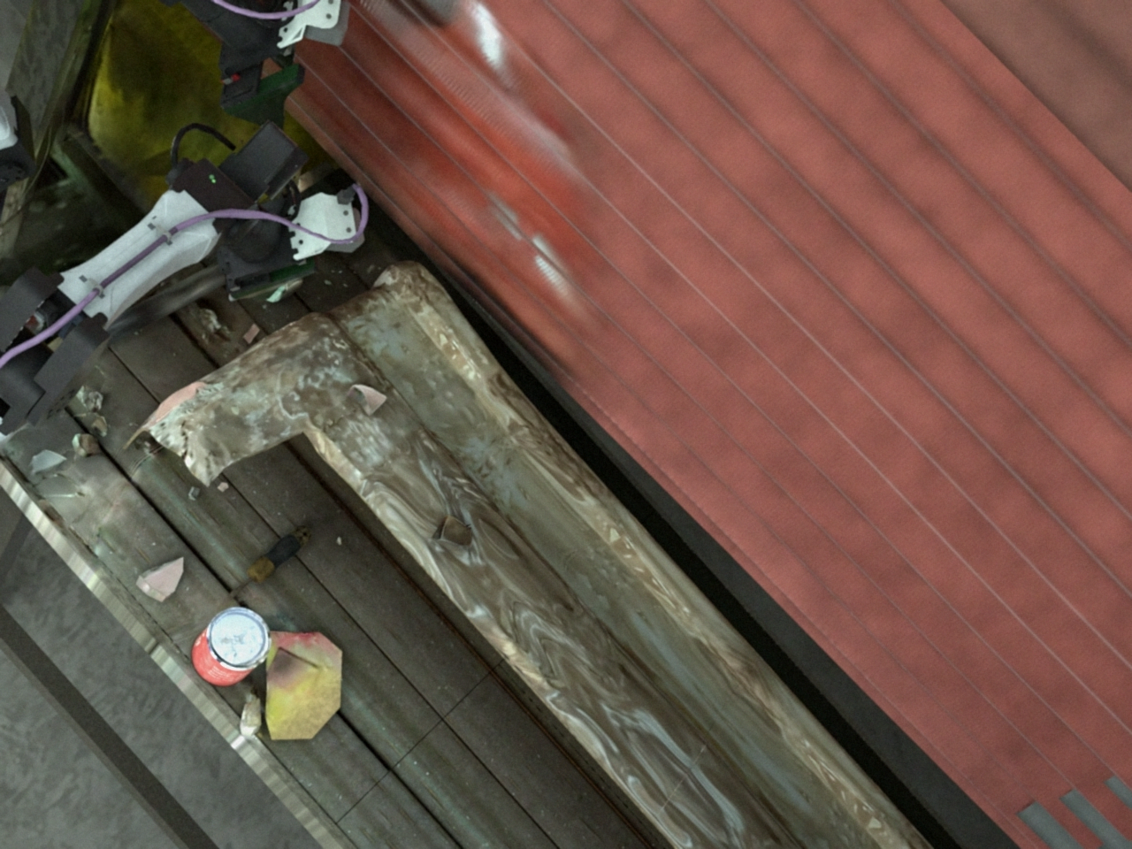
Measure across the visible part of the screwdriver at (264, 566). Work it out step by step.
Physical size ≈ 12.6 cm
Opposite edges: (230, 597), (308, 528)
Size in pixels = √((308 − 230)² + (597 − 528)²) = 104 px
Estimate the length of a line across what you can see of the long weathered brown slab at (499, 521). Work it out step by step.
Physical size ≈ 92.1 cm
Opposite edges: (254, 344), (901, 812)
Size in pixels = √((901 − 254)² + (812 − 344)²) = 799 px
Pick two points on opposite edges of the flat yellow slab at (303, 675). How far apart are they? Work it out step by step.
Physical size ≈ 12.2 cm
Opposite edges: (302, 738), (304, 632)
Size in pixels = √((304 − 302)² + (738 − 632)²) = 106 px
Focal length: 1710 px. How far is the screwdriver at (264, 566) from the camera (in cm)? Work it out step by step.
Depth = focal length × physical size / size in pixels = 1710 × 12.6 / 104 = 207.2 cm
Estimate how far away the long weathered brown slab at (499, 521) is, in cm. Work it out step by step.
Depth = focal length × physical size / size in pixels = 1710 × 92.1 / 799 = 197.1 cm
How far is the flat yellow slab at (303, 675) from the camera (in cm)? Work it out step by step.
Depth = focal length × physical size / size in pixels = 1710 × 12.2 / 106 = 196.8 cm
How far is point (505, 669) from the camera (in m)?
2.07
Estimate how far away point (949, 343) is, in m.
1.72
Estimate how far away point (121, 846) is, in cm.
241.5
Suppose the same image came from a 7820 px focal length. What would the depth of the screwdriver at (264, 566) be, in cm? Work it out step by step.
Depth = focal length × physical size / size in pixels = 7820 × 12.6 / 104 = 947.4 cm
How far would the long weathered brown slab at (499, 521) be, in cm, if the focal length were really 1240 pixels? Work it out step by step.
Depth = focal length × physical size / size in pixels = 1240 × 92.1 / 799 = 142.9 cm
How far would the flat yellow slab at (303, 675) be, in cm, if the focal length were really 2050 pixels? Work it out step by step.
Depth = focal length × physical size / size in pixels = 2050 × 12.2 / 106 = 235.9 cm
